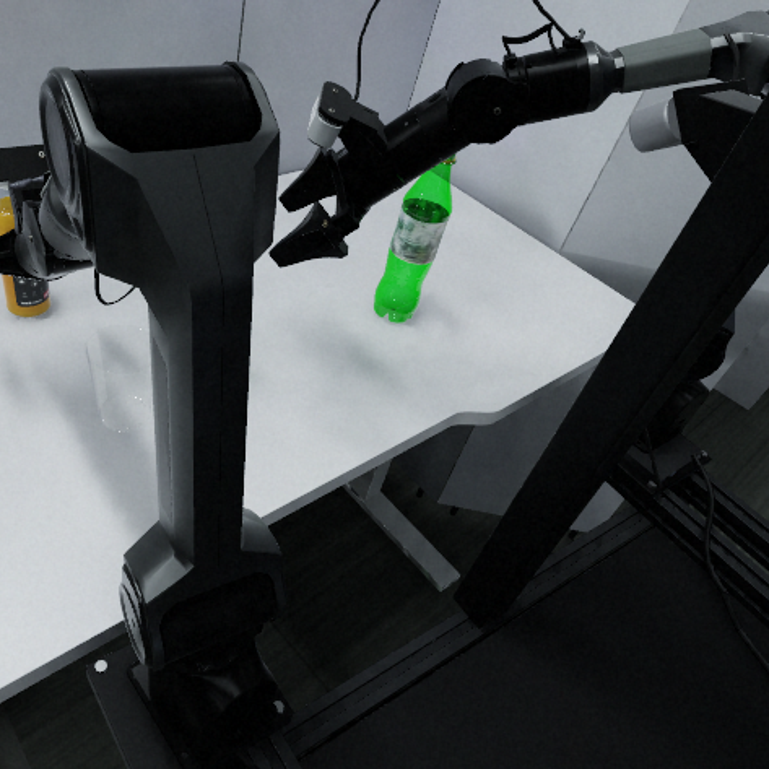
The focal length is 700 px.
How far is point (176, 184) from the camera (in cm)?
29.3
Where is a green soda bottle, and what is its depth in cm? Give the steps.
Pixel: (408, 251)
Endpoints: (395, 228), (440, 242)
Size in pixels = √((440 - 395)² + (242 - 228)²) = 47 px
Actual size ≈ 6.0 cm
Depth = focal length × actual size / size in pixels = 700 × 6.0 / 47 = 89.4 cm
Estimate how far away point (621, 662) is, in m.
0.660
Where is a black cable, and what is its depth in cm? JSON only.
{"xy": [712, 501], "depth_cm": 75.9}
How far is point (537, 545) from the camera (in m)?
0.569
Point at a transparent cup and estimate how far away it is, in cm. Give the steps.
Pixel: (111, 345)
Endpoints: (116, 325), (121, 432)
Size in pixels = √((121 - 116)² + (432 - 325)²) = 107 px
Actual size ≈ 11.5 cm
Depth = focal length × actual size / size in pixels = 700 × 11.5 / 107 = 75.2 cm
